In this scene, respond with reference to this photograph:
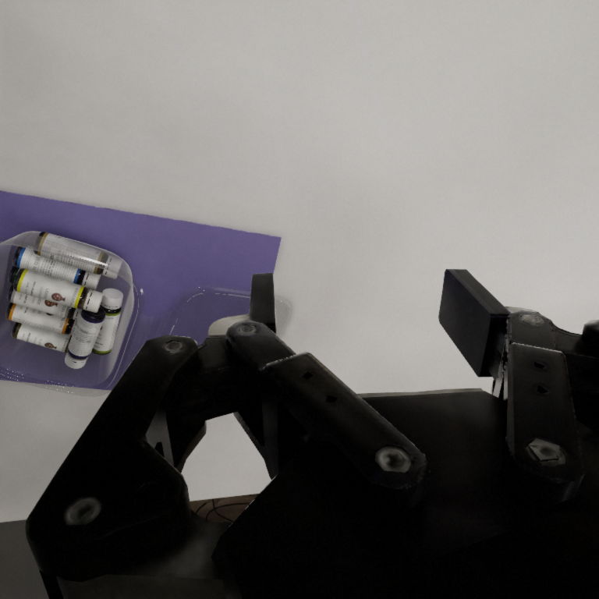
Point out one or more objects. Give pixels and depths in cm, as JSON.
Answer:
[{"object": "white bottle", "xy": [79, 338], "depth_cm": 49.1}]

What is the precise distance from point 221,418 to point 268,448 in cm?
57.4

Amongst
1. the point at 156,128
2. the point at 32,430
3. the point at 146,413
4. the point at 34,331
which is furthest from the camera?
the point at 32,430

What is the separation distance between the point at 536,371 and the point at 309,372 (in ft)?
0.157

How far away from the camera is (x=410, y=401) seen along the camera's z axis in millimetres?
101

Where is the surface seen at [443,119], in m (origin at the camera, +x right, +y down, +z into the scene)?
(0.134, -0.167, 0.433)

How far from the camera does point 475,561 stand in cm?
4.5

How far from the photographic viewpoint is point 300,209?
1.563 feet

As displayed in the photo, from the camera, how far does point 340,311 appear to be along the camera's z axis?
561mm

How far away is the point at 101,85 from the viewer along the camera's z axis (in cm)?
39.4

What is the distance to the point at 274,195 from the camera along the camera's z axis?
0.465 metres

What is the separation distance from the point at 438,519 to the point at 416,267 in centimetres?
47.7

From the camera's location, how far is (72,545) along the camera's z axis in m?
0.068

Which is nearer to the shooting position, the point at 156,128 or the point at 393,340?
the point at 156,128

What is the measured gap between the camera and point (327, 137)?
435mm

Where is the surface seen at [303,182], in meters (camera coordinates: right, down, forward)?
(0.003, -0.115, 0.459)

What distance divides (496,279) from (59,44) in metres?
0.493

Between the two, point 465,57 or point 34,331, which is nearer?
point 465,57
